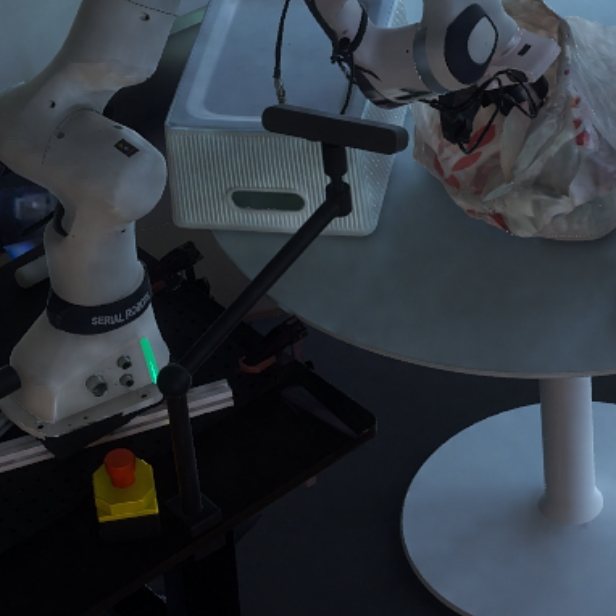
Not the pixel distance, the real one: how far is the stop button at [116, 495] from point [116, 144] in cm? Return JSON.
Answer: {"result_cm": 42}
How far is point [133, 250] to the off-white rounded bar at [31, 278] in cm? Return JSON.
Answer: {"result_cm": 37}
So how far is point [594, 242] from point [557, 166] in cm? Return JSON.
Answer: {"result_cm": 15}
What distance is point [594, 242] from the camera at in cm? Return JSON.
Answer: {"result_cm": 414}
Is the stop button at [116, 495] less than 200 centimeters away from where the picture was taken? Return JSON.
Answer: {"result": false}
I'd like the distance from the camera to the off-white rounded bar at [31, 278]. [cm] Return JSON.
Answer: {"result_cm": 415}
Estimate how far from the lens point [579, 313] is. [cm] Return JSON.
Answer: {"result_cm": 403}
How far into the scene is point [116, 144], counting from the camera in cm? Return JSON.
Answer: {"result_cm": 366}
